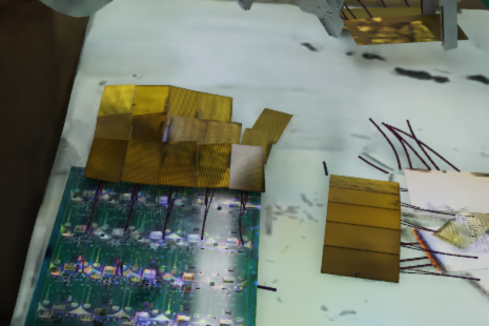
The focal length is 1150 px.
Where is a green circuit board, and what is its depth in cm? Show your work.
Pixel: (101, 325)
Edge pixels: (43, 261), (257, 281)
Apparent size = sqrt((257 - 43)^2 + (281 - 261)^2) = 215 px
Actual size ≈ 14.2 cm
Distance from the camera = focal length * actual size / apparent size = 1150 * 14.2 / 215 = 76.0 cm
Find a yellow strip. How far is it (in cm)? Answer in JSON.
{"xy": [430, 31], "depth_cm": 101.7}
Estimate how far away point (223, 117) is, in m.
0.93
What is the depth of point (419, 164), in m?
0.89
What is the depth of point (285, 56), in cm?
103.5
